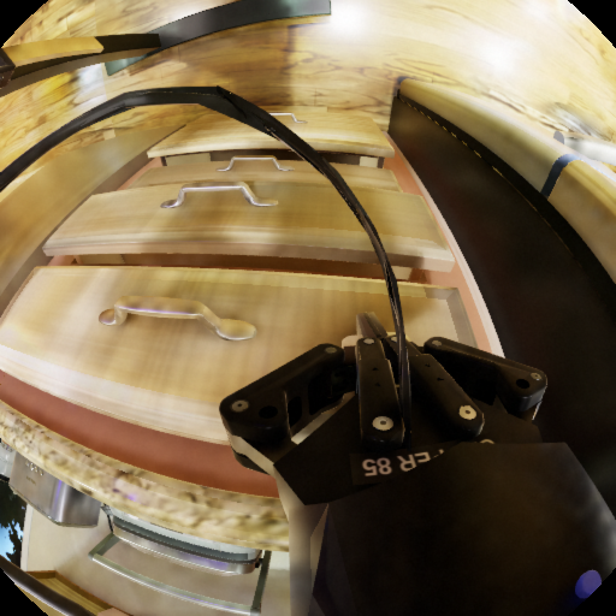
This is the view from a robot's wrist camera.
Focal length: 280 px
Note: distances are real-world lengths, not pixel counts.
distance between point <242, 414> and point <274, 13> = 80.6 cm.
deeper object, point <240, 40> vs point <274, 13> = Point <240, 40>.
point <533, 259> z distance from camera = 18.2 cm.
